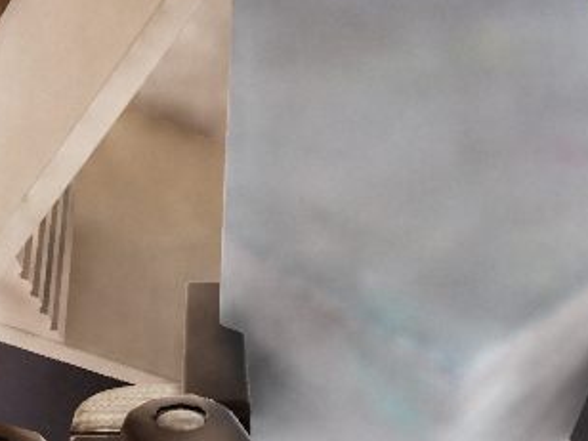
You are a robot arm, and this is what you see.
depth to the surface at (545,0)	0.166 metres
depth to the surface at (260,308)	0.141 metres
depth to the surface at (566,258)	0.137 metres
